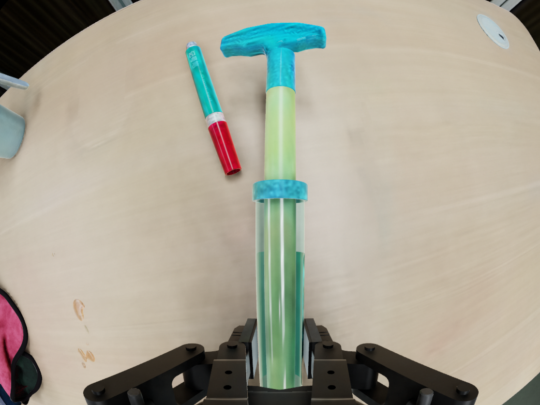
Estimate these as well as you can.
In the gripper's frame of reference, is the light blue mug at column 19, row 142 up or down from the jaws' axis, and how much? Tell me briefly. Answer: Moving 18.1cm up aligns it.
What's the approach-axis offset to the light blue mug at column 19, row 142 from the fingertips? Tell me briefly. Answer: 4.5cm.
In which lateral direction, left or right, does the light blue mug at column 19, row 142 sit relative to the gripper? Tell me briefly. Answer: Left, that's it.
